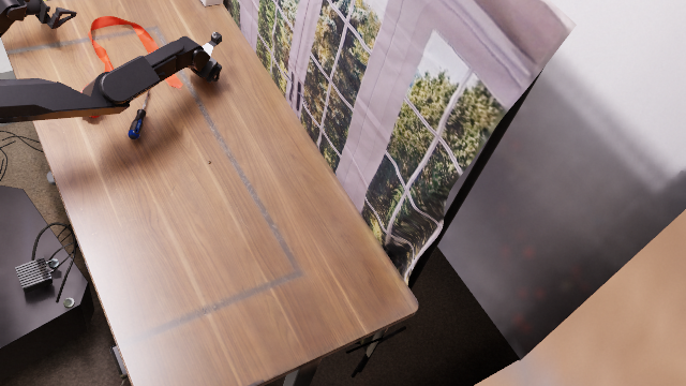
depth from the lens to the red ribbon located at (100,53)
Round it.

~2.0 metres

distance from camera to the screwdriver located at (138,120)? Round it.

~1.8 metres

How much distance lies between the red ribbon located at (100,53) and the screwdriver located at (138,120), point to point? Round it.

~0.3 metres

